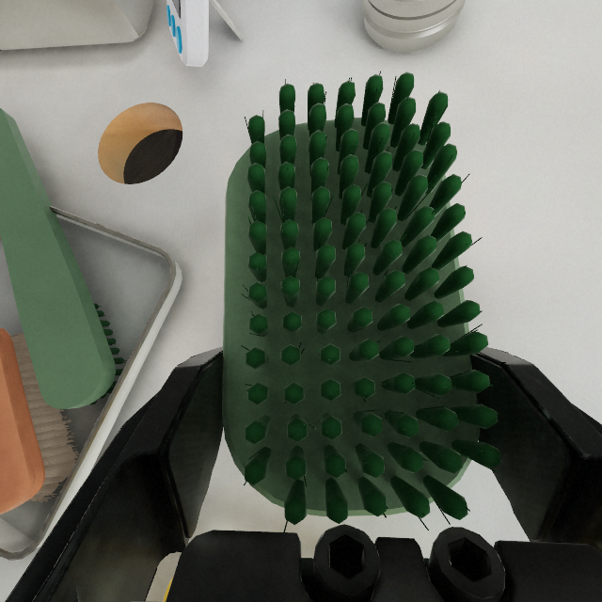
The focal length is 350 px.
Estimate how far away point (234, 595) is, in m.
0.026
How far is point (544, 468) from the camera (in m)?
0.064
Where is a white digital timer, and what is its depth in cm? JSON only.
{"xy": [193, 38], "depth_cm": 18.7}
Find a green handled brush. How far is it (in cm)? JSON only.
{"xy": [61, 289], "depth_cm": 17.8}
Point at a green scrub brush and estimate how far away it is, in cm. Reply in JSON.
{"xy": [356, 263], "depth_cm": 8.4}
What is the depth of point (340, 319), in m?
0.097
